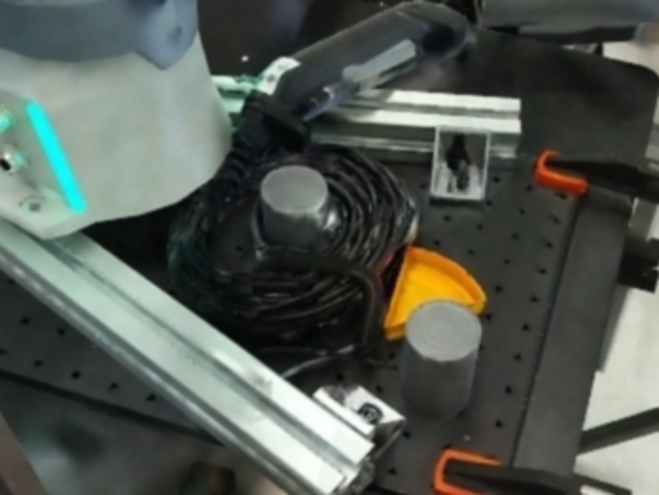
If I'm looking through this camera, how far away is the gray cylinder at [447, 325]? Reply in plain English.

Looking through the camera, the gray cylinder at [447, 325] is about 48.7cm away.

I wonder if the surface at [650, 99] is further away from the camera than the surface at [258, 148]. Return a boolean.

True

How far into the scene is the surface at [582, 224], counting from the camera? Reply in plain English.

The estimated depth of the surface at [582, 224] from the camera is 63.4cm.

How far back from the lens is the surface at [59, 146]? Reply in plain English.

The distance from the camera to the surface at [59, 146] is 50.8cm.

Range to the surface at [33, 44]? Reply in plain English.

The surface at [33, 44] sits 47.4cm from the camera.

